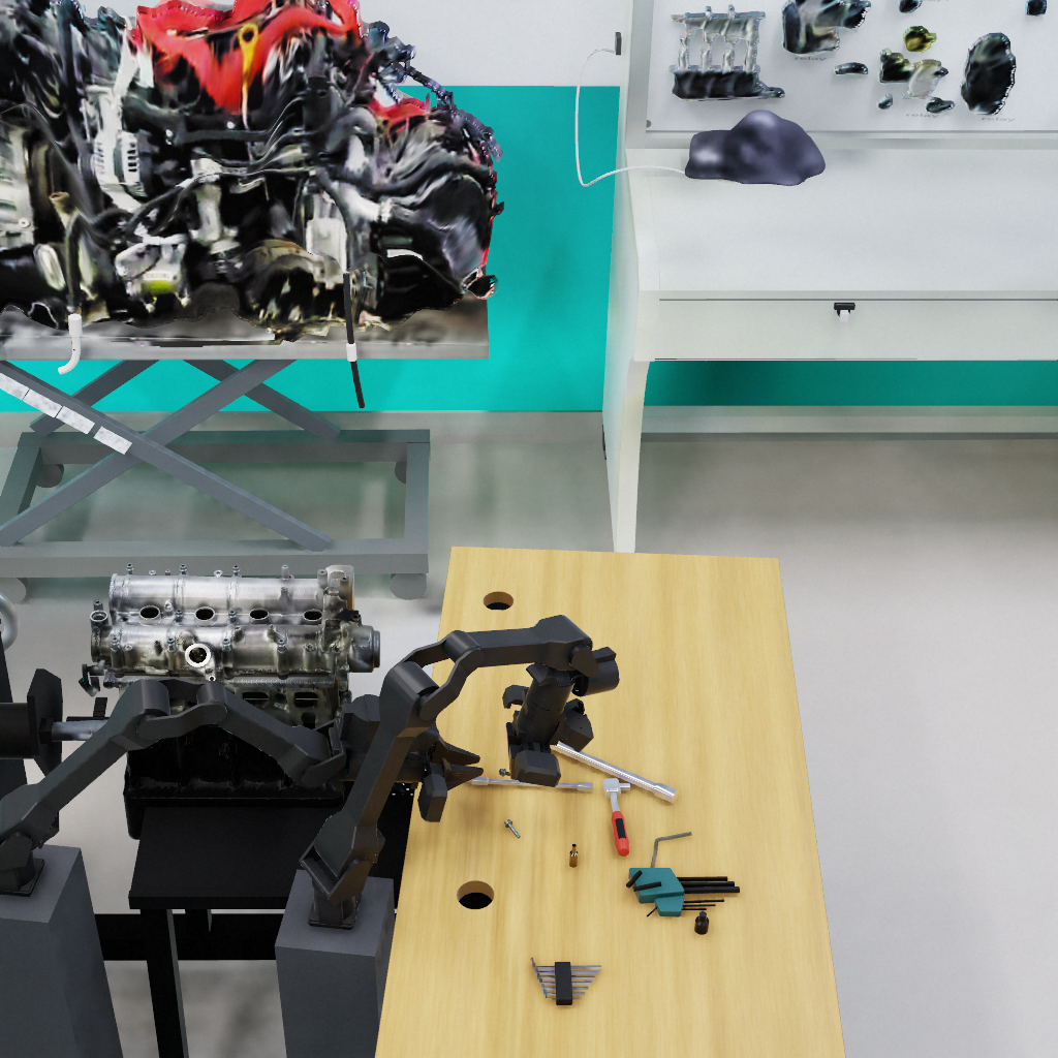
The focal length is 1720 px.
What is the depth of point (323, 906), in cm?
235.7
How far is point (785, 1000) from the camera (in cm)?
229.8
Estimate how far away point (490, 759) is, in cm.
265.3
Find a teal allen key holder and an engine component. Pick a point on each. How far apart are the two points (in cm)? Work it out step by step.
Teal allen key holder: at (654, 882), depth ≈ 242.7 cm
Engine component: at (314, 641), depth ≈ 257.3 cm
Difference across the image ≈ 59.9 cm
Depth difference = 257.3 - 242.7 = 14.6 cm
Total distance = √(difference across the image² + depth difference²) = √(59.9² + 14.6²) = 61.7 cm
